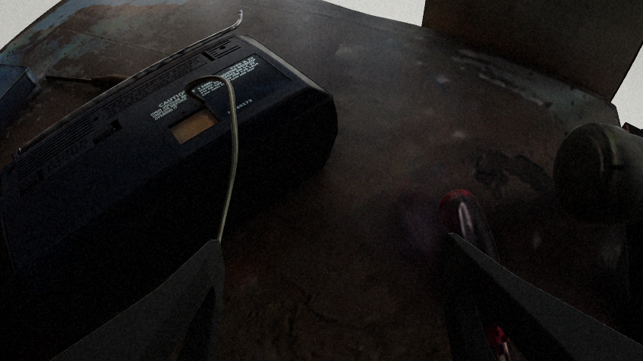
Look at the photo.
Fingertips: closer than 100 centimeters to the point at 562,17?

yes

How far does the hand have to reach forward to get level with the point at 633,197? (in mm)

63 millimeters along the approach axis.

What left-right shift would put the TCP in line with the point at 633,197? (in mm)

My estimate is 206 millimeters to the right.

